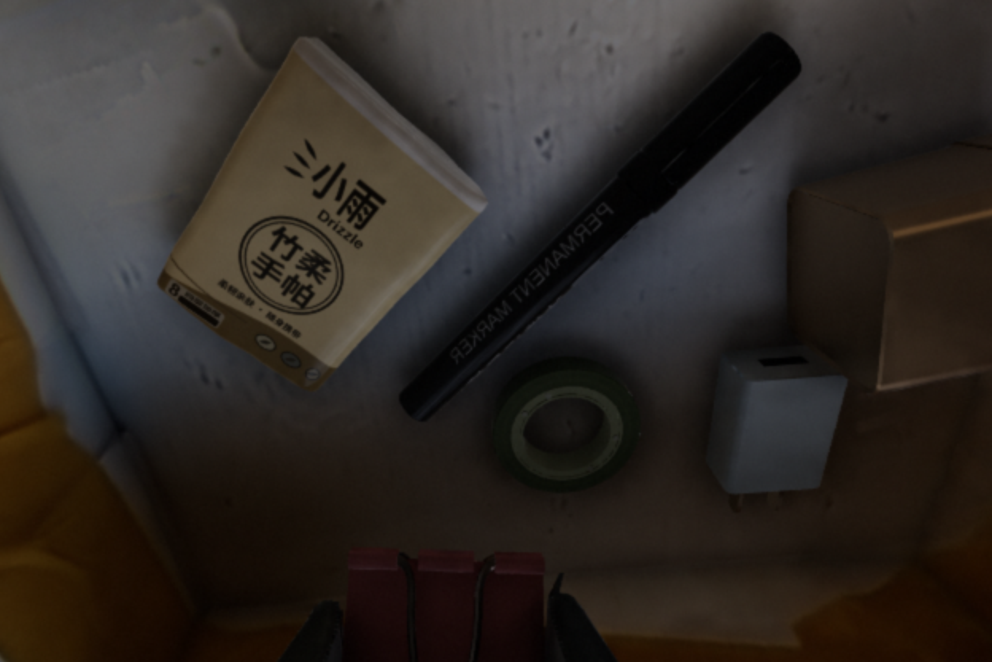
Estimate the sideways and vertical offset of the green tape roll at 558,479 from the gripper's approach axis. 1.4in right and 1.7in down
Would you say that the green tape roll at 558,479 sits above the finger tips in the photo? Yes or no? yes
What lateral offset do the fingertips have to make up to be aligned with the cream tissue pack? 0.9in left
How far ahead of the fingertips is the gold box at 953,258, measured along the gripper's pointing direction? 2.3in
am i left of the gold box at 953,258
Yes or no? yes
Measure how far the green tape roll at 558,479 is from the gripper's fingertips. 4.2in
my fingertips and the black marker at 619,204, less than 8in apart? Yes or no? yes
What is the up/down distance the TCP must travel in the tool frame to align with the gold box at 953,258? 1.8in up
